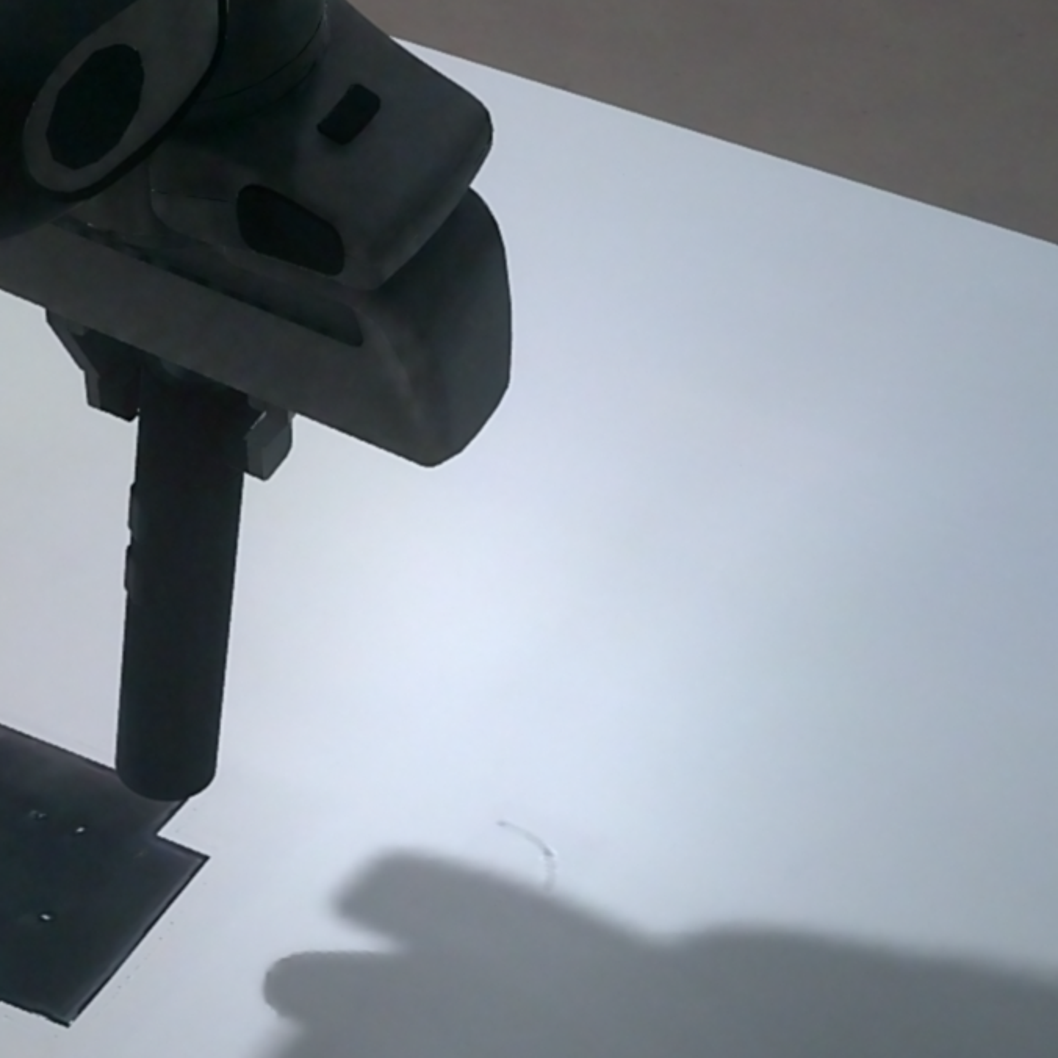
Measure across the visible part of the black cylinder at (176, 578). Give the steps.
Actual size ≈ 3.5 cm
Edges: (123, 573), (234, 584)
Size in pixels = √((234 - 123)² + (584 - 573)²) = 112 px
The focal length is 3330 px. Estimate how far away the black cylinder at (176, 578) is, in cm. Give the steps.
Depth = focal length · actual size / size in pixels = 3330 · 3.5 / 112 = 104.1 cm
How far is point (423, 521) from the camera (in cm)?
140.6
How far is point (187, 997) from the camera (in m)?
1.174
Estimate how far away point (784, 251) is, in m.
1.595
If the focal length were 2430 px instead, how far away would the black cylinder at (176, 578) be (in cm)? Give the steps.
Depth = focal length · actual size / size in pixels = 2430 · 3.5 / 112 = 75.9 cm
